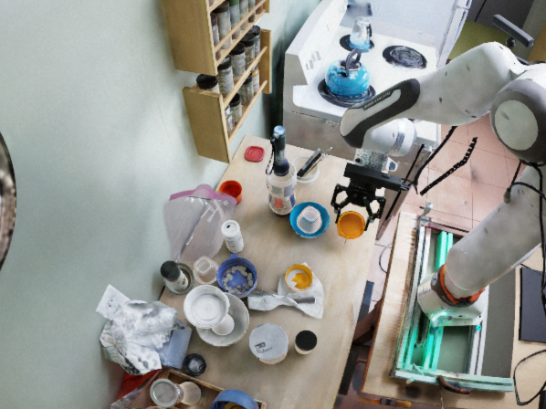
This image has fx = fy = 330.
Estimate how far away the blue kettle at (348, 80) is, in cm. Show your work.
True size ≈ 17.0 cm
Endpoints: (339, 58), (355, 95)
Apparent size = √((355 - 339)² + (95 - 58)²) = 40 px
Depth = focal length × true size / apparent size = 330 × 17.0 / 40 = 140.2 cm
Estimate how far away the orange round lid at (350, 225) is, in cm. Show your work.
True size ≈ 7.7 cm
Endpoints: (337, 225), (364, 225)
Apparent size = 364 - 337 = 27 px
Depth = focal length × true size / apparent size = 330 × 7.7 / 27 = 94.1 cm
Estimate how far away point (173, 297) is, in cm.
81.0
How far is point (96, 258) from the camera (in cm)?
52.3
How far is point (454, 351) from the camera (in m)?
0.79
